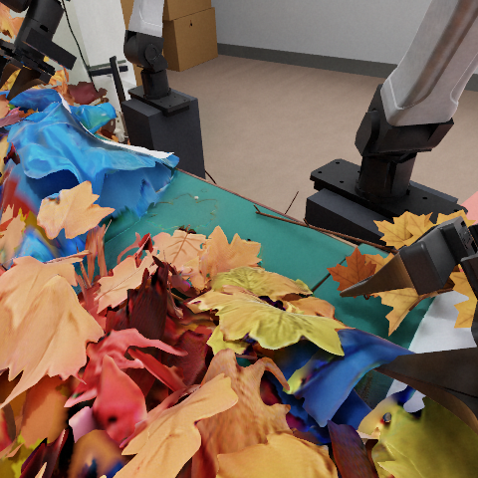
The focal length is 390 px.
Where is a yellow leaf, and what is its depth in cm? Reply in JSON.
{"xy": [267, 281], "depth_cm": 41.2}
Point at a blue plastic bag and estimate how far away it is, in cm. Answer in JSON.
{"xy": [317, 385], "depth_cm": 26.7}
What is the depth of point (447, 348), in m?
0.358
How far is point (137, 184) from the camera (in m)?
0.585
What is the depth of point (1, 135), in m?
0.593
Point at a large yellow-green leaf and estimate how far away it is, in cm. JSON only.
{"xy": [255, 319], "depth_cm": 30.8}
